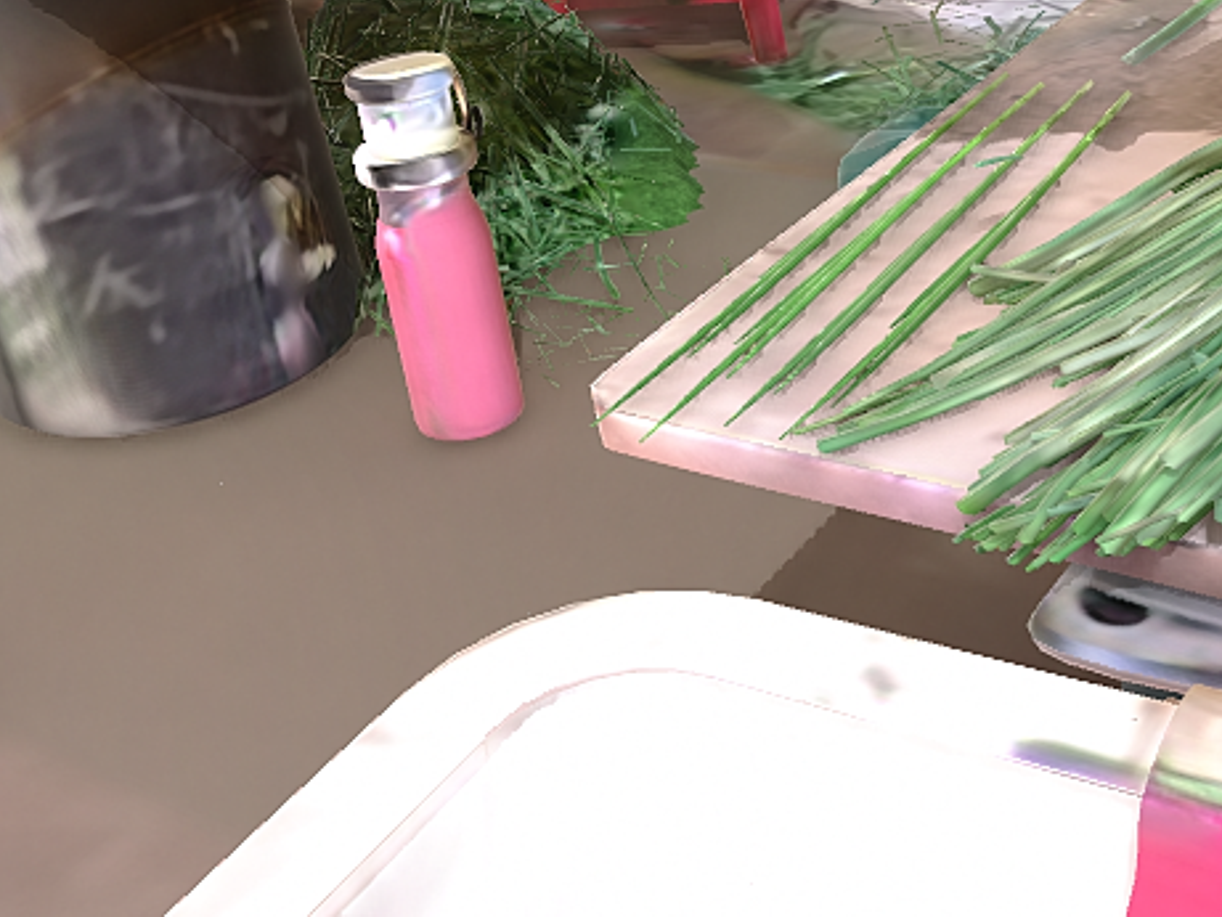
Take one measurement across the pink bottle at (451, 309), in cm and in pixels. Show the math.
True span ≈ 7.3 cm
Endpoints: (392, 322), (503, 298)
Span in pixels = √((503 − 392)² + (322 − 298)²) = 114 px
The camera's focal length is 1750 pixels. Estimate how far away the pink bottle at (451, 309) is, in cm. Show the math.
Depth = focal length × true span ÷ span in pixels = 1750 × 7.3 ÷ 114 = 112.1 cm
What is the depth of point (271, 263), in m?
1.22
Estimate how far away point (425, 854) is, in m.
0.35
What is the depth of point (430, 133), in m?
1.09
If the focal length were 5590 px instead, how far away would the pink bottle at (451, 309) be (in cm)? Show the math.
Depth = focal length × true span ÷ span in pixels = 5590 × 7.3 ÷ 114 = 358.0 cm
